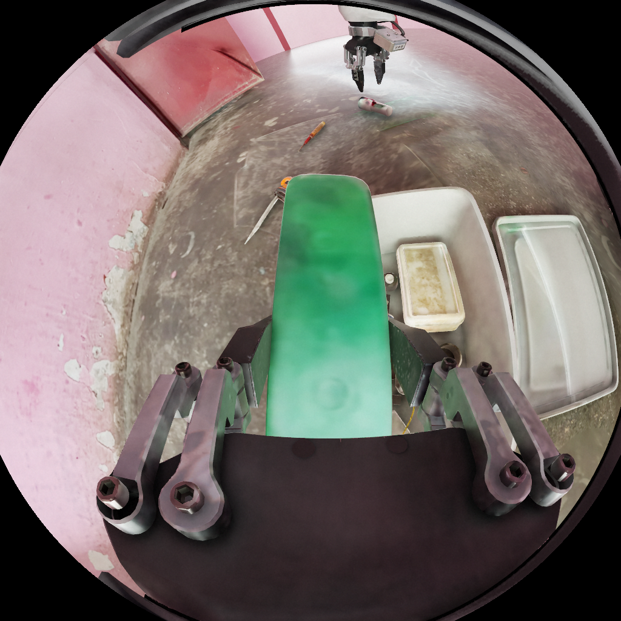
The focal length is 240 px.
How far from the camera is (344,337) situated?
11.0 centimetres

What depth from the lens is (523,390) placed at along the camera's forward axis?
0.574 ft

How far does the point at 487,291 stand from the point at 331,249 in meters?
0.14

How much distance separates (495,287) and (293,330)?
161mm

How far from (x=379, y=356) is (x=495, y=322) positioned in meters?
0.13

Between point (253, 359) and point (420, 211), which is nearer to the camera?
point (253, 359)

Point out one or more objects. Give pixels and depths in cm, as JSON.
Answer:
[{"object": "flashlight", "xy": [373, 105], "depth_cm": 36.5}, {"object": "beige hinged box", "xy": [429, 311], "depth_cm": 20.0}, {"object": "long green box", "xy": [332, 373], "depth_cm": 10.5}]

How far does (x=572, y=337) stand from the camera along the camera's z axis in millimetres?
160

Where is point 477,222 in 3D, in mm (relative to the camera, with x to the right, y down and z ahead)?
(148, -78, 162)

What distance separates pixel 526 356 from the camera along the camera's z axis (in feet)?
0.60

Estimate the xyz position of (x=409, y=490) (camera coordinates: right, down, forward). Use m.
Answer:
(0.018, 0.032, 0.031)

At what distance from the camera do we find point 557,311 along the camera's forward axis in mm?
179

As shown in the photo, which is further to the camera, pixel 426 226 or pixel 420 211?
pixel 426 226

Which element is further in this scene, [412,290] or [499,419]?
[412,290]

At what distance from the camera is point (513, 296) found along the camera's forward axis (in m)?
0.20

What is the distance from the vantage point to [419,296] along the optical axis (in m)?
0.21

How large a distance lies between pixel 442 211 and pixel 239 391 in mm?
247

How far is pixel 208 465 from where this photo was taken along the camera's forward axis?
3.0 cm
